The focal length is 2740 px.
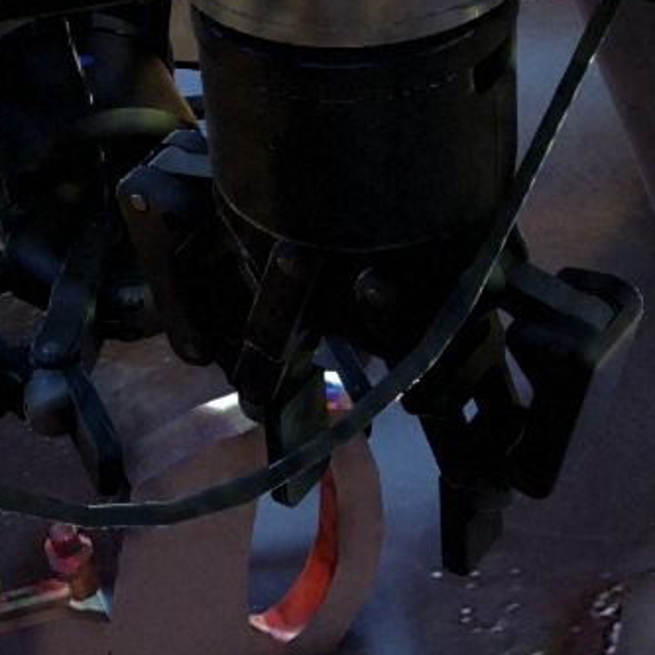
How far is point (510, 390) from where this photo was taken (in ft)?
2.32

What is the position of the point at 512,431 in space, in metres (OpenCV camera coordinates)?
(0.047, 0.026, 0.697)

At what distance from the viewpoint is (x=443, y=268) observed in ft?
2.17

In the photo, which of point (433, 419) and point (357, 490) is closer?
point (433, 419)

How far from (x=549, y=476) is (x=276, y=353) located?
0.08m

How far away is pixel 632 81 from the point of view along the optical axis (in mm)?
952

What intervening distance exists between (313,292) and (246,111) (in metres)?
0.08

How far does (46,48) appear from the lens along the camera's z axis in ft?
2.91

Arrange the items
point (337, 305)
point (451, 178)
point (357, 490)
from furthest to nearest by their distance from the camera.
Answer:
point (357, 490)
point (337, 305)
point (451, 178)

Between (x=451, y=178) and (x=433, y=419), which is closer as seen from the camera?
(x=451, y=178)

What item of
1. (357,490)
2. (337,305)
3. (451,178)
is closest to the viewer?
(451,178)

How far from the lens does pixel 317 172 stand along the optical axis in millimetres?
629

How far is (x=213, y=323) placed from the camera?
0.73m

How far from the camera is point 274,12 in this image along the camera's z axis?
1.953ft

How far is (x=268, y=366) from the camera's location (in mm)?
719

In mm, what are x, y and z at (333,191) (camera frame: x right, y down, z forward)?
(1, -31, 631)

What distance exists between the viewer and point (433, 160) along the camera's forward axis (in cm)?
63.0

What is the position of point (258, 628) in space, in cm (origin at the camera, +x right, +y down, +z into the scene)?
(-2.2, 9.4, 85.9)

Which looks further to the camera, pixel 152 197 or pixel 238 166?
pixel 152 197

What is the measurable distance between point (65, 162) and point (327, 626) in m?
0.17

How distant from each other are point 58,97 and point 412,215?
0.26 meters

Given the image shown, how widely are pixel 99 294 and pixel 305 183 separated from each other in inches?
8.61

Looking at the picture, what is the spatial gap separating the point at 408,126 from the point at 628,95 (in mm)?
356
